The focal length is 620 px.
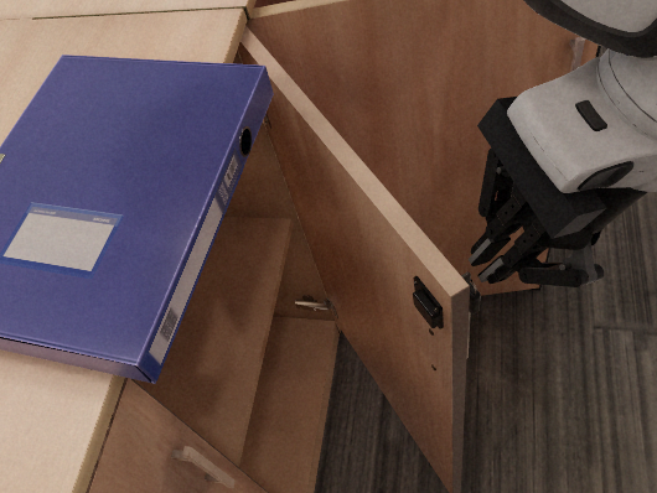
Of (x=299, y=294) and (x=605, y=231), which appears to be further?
(x=605, y=231)

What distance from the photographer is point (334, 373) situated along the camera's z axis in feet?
4.59

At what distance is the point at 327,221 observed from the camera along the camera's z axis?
823 millimetres

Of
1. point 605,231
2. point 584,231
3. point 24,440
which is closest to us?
point 584,231

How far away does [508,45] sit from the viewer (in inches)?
31.56

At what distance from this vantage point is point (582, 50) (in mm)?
784

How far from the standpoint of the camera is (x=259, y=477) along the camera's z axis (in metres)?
1.23

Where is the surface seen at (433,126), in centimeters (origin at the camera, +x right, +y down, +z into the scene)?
(15.5, -17.8, 92.0)

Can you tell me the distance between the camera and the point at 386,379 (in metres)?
1.14

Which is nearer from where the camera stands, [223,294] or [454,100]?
[454,100]

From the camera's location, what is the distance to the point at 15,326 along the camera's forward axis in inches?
19.08

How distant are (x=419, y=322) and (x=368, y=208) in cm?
14.2

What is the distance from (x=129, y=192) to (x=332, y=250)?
0.42 metres

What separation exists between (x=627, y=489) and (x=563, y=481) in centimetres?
11.4

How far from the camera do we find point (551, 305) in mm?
1401

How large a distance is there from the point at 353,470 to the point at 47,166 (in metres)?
0.94

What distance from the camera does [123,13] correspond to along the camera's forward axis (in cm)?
75.7

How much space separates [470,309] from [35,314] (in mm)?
390

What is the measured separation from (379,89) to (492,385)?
75.3 centimetres

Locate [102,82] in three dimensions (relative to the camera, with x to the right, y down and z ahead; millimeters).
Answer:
(-231, -168, 629)

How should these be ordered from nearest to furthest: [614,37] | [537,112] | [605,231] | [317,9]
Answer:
[614,37], [537,112], [317,9], [605,231]

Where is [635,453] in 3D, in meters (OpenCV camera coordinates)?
(0.594, 0.402, 1.211)

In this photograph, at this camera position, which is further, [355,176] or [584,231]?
[355,176]
